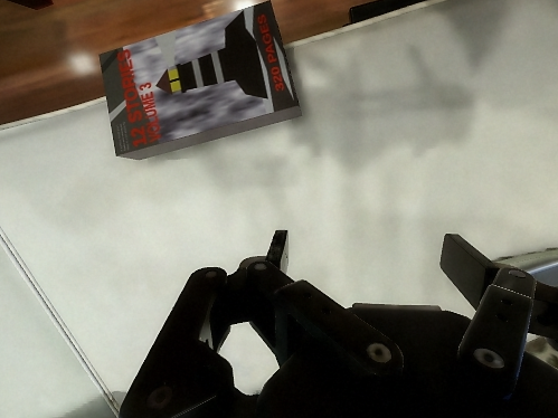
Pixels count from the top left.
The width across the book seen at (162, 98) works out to 10.6 cm.
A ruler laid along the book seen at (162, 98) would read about 17.1 cm.
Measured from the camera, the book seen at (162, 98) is 24.3 cm away.
